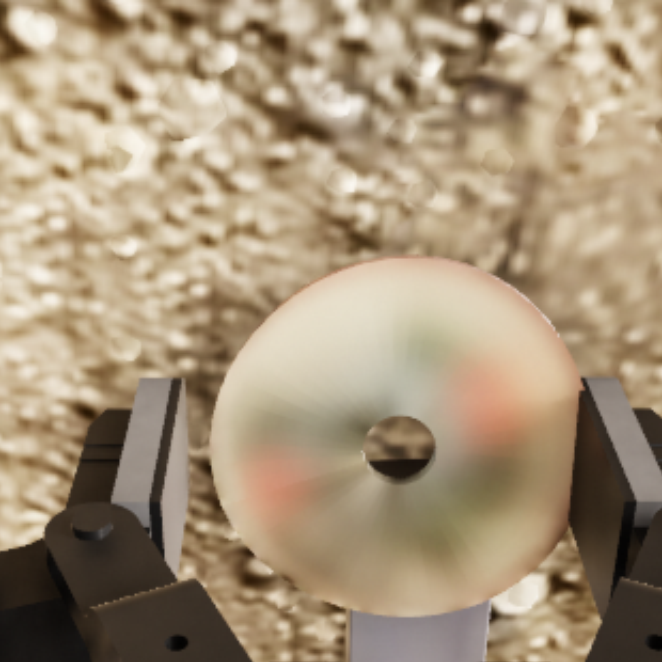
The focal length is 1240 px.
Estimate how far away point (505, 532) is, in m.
0.198
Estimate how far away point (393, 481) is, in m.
0.196
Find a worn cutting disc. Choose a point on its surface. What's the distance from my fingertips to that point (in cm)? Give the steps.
Where the fingertips would meet: pixel (375, 433), depth ≈ 19.9 cm
Worn cutting disc: pixel (280, 391), depth ≈ 19.0 cm
Forward = object depth - fingertip depth = 19.0 - 19.9 = -0.9 cm
Right of the fingertips ≈ -1.5 cm
Down from the fingertips ≈ -0.7 cm
Distance = sqrt(forward^2 + right^2 + down^2) = sqrt((-0.9)^2 + (-1.5)^2 + (-0.7)^2) = 1.9 cm
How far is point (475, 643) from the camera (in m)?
0.220
